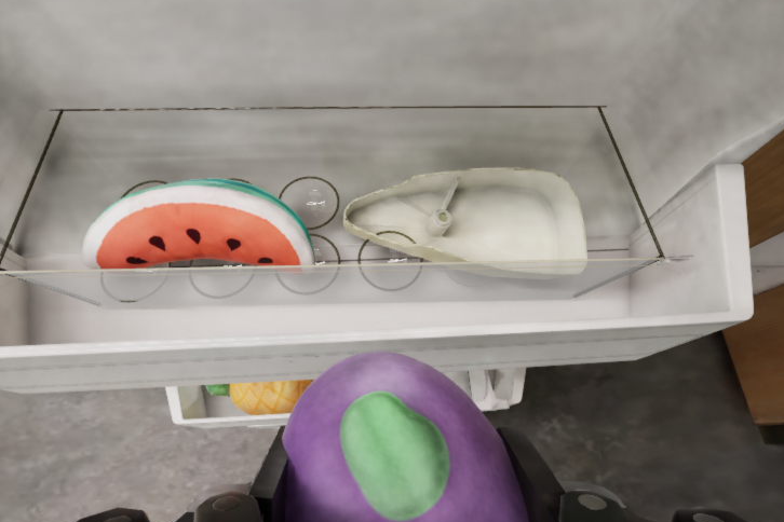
In the direction the gripper is pointing, how far off is the hollow pointed oval shell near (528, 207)?
A) 31.5 centimeters B) 15.7 centimeters C) 63.3 centimeters
B
In the direction the gripper is pointing, how far off is the watermelon plush toy near (157, 222)?
A) 19.4 centimeters B) 13.8 centimeters C) 9.8 centimeters
C
what correction lines the end effector up with the hollow pointed oval shell? horizontal and vertical
A) left 9.5 centimeters and up 9.0 centimeters B) right 9.5 centimeters and down 9.0 centimeters C) left 9.5 centimeters and down 9.0 centimeters D) right 9.5 centimeters and up 9.0 centimeters
D
